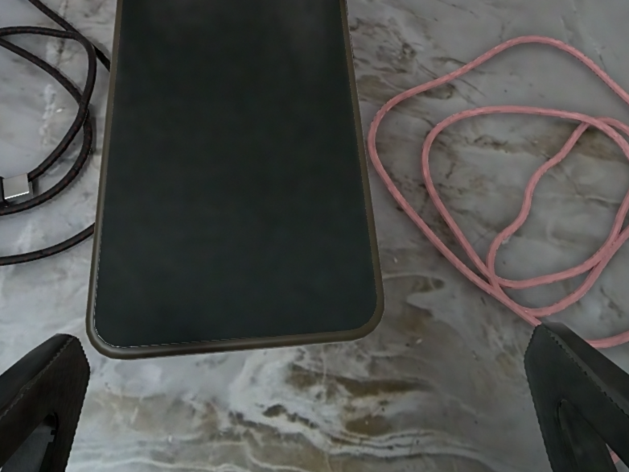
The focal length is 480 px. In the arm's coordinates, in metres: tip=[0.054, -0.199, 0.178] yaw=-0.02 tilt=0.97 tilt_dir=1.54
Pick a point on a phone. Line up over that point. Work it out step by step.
Phone: pixel (243, 101)
Spot straight below the gripper: (302, 361)
Error right in the image ≈ -0.018 m
Error up in the image ≈ 0.071 m
Image right, in the arm's axes = (cos(yaw), sin(yaw)) = (cos(-0.02), sin(-0.02)) = (1.000, -0.020)
Image up, in the arm's axes = (-sin(yaw), cos(yaw)) = (0.020, 1.000)
Move = error right × image right + error up × image up = -0.018 × (1.000, -0.020) + 0.071 × (0.020, 1.000) = (-0.017, 0.071) m
New position = tip + move = (0.054, -0.199) + (-0.017, 0.071) = (0.037, -0.128) m
Length of the move = √((-0.017)² + 0.071²) = 0.073 m
Lined up before moving (within 0.02 m)? 0.073 ≥ 0.02, so no
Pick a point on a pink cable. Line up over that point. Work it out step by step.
Pink cable: pixel (615, 239)
Spot straight below the gripper: (302, 361)
Error right in the image ≈ 0.164 m
Error up in the image ≈ 0.057 m
Image right, in the arm's axes = (cos(yaw), sin(yaw)) = (cos(-0.02), sin(-0.02)) = (1.000, -0.020)
Image up, in the arm's axes = (-sin(yaw), cos(yaw)) = (0.020, 1.000)
Move = error right × image right + error up × image up = 0.164 × (1.000, -0.020) + 0.057 × (0.020, 1.000) = (0.165, 0.054) m
New position = tip + move = (0.054, -0.199) + (0.165, 0.054) = (0.219, -0.145) m
Length of the move = √(0.165² + 0.054²) = 0.174 m
Lined up before moving (within 0.02 m)? 0.174 ≥ 0.02, so no
